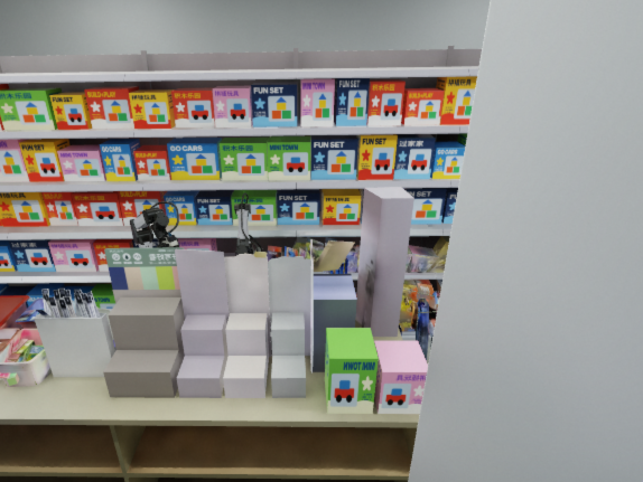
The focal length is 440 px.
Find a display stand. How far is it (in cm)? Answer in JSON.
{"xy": [290, 319], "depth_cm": 182.2}
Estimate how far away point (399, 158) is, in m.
2.784
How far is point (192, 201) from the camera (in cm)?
300.5
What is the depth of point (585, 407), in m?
0.896
